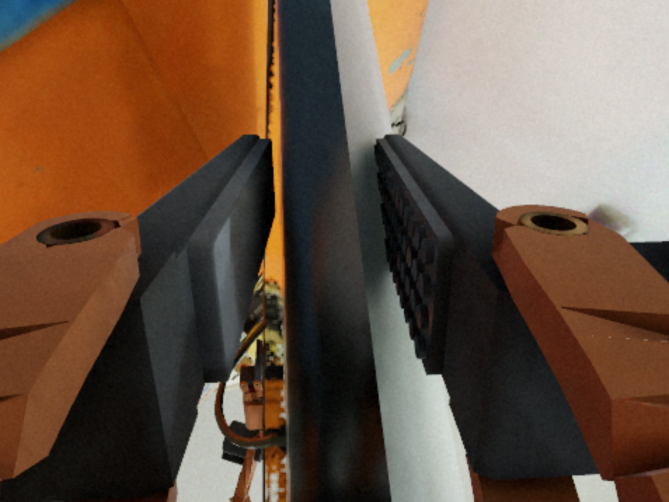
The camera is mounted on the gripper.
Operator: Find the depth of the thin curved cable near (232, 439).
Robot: Its depth is about 28.2 cm.
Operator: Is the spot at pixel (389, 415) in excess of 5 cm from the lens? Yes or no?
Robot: yes
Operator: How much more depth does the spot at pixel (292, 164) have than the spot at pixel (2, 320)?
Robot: Something like 5.1 cm.
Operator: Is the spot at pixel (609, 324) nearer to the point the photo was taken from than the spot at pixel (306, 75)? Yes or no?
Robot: yes
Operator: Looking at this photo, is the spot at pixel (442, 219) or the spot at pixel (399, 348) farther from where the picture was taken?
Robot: The spot at pixel (399, 348), it's more distant.
